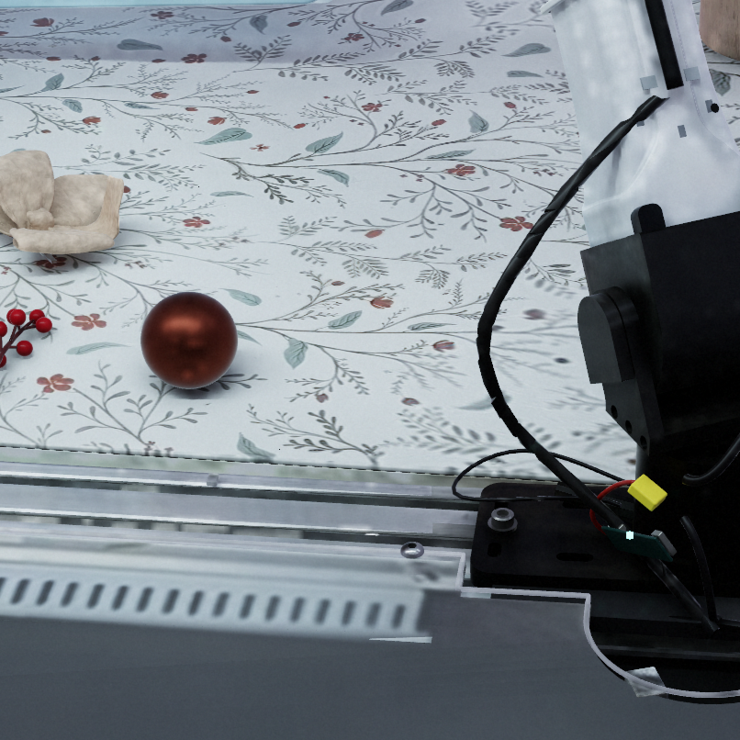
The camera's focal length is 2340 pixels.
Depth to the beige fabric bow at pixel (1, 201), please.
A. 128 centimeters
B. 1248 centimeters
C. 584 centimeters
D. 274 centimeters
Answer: A. 128 centimeters
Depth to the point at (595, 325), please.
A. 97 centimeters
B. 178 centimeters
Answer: A. 97 centimeters
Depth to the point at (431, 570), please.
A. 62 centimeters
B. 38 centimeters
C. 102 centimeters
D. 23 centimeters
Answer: C. 102 centimeters
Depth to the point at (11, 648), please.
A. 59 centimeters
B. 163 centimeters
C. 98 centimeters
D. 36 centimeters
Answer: C. 98 centimeters
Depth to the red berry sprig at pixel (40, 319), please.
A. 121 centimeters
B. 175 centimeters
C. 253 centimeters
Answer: A. 121 centimeters
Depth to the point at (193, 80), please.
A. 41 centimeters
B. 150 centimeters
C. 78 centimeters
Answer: B. 150 centimeters
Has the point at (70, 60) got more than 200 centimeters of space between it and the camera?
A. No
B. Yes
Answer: A. No
